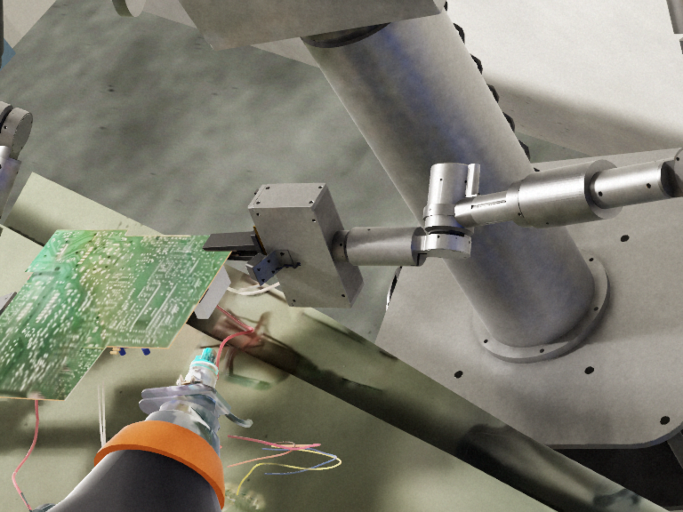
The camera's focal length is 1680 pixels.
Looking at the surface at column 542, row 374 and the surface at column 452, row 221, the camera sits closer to the surface at column 452, row 221.
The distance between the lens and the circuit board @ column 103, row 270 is 2.0 meters.
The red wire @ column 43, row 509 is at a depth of 2.1 meters.
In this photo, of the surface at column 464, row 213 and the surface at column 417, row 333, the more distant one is the surface at column 417, row 333.
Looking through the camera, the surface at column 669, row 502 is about 2.1 meters away.
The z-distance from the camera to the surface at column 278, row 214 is 1.9 meters.
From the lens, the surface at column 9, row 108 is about 2.2 meters away.
